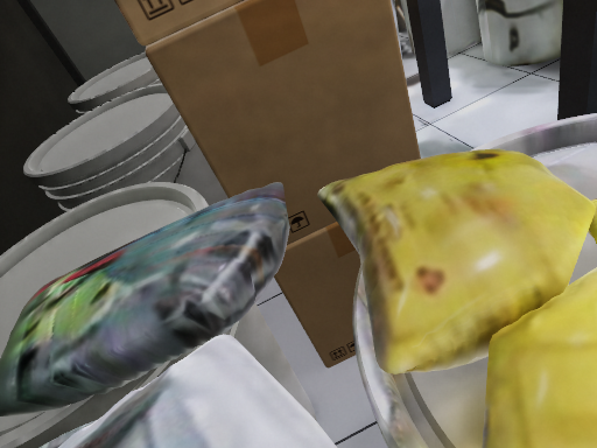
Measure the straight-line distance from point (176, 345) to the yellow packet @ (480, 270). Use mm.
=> approx. 179 millimeters
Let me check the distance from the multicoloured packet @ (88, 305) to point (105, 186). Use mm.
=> approx. 449 millimeters
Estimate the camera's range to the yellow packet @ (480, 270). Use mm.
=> approx. 164 millimeters
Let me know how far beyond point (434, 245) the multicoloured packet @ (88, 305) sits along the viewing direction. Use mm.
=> approx. 63 millimeters
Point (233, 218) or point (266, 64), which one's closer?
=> point (233, 218)
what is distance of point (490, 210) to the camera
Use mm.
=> approx. 179 millimeters
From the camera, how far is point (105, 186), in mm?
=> approx. 637 millimeters
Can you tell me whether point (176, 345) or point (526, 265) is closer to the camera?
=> point (526, 265)
